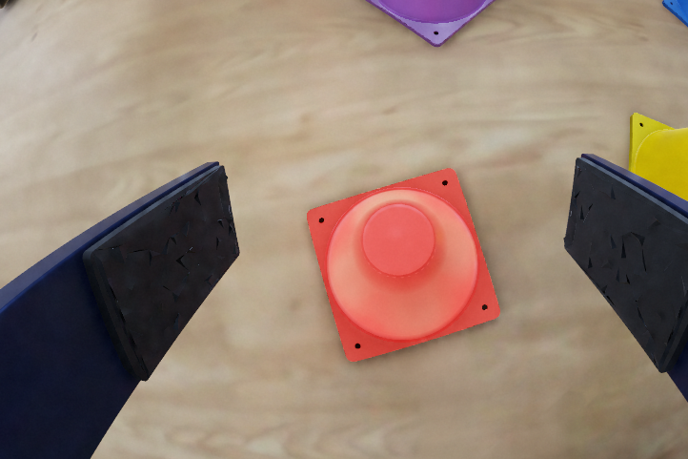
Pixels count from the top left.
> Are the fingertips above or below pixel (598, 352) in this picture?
above
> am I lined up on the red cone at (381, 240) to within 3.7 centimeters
yep
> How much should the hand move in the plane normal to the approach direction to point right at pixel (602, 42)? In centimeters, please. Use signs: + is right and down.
22, -8
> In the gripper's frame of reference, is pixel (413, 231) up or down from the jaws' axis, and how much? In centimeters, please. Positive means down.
2
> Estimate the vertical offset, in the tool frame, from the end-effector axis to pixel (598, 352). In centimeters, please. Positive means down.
18
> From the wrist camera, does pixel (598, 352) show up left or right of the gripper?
right
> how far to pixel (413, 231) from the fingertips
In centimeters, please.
4
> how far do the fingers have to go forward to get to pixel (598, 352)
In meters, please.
0.13
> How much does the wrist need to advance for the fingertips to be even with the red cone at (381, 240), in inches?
1
